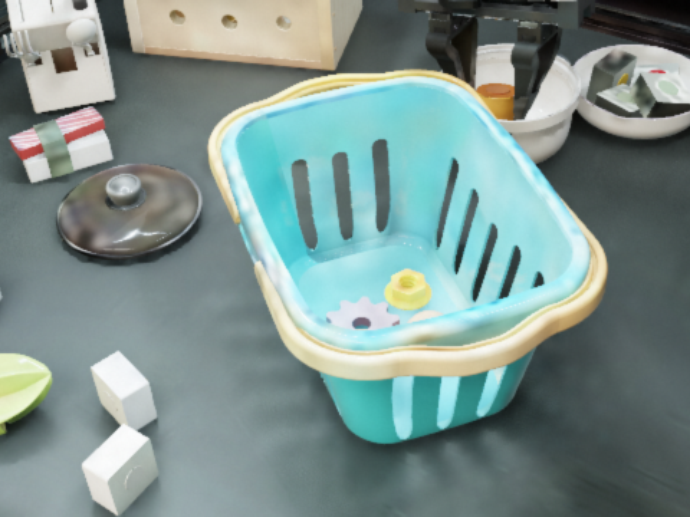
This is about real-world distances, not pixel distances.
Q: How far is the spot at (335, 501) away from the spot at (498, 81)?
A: 17.5 inches
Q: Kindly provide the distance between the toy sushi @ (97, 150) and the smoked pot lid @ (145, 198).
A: 3.5 inches
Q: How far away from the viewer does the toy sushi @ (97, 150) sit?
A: 34.7 inches
